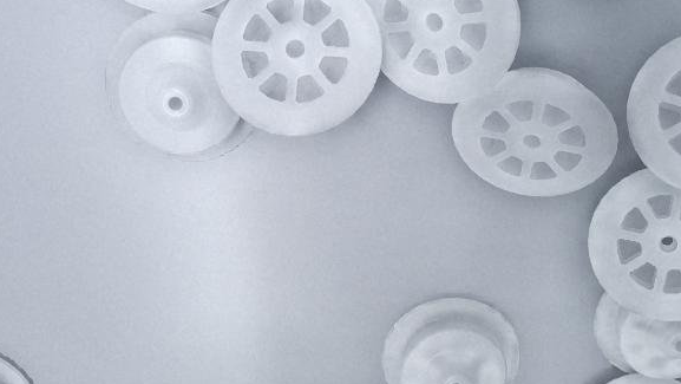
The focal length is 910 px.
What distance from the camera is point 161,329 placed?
0.184m

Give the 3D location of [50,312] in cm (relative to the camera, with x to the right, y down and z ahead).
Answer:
(-5.8, 2.4, 18.3)

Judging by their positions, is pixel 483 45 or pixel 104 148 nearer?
pixel 483 45

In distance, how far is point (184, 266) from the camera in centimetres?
17.9

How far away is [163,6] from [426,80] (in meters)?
0.046

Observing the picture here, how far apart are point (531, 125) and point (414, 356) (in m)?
0.053

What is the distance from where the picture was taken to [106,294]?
0.181 m

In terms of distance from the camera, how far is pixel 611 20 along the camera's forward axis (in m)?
0.159

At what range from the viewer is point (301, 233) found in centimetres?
17.6

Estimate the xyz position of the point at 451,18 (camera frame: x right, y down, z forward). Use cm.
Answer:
(1.8, -2.8, 14.6)

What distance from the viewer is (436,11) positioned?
0.147 m

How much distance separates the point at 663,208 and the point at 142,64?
0.098 metres

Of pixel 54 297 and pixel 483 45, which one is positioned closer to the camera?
pixel 483 45

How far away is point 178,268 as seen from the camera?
7.05 inches

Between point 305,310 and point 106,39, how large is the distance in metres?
0.064

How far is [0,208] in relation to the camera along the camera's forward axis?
17.5 centimetres
